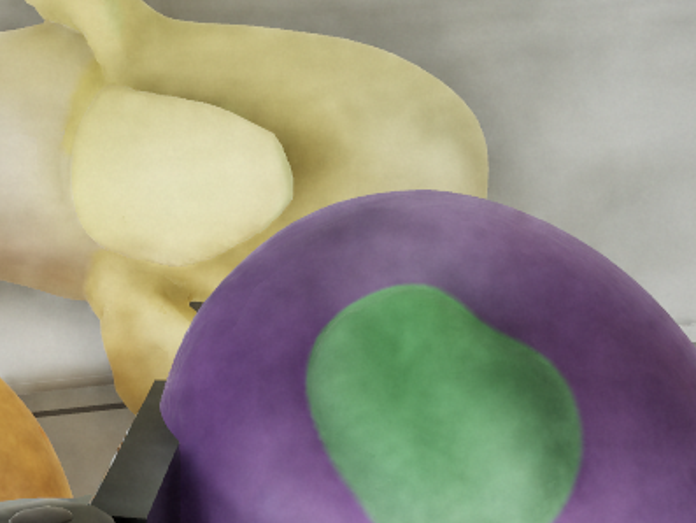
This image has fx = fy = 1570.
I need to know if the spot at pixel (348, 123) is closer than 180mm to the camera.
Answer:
No.
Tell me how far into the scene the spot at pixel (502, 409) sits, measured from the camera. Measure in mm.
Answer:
The distance from the camera to the spot at pixel (502, 409) is 139mm.
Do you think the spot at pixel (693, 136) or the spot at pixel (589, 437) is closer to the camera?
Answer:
In this photo, of the spot at pixel (693, 136) and the spot at pixel (589, 437), the one closer to the camera is the spot at pixel (589, 437).
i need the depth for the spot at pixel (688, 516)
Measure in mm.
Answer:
From the lens, the spot at pixel (688, 516) is about 142mm away.
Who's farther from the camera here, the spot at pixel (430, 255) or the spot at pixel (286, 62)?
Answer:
Checking the spot at pixel (430, 255) against the spot at pixel (286, 62), the farther from the camera turns out to be the spot at pixel (286, 62).
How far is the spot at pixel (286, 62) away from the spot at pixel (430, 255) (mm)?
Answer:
The spot at pixel (430, 255) lies at a distance from the spot at pixel (286, 62) of about 136mm.
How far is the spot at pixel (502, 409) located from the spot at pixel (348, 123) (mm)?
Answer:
Measured point to point, the spot at pixel (502, 409) and the spot at pixel (348, 123) are 145mm apart.
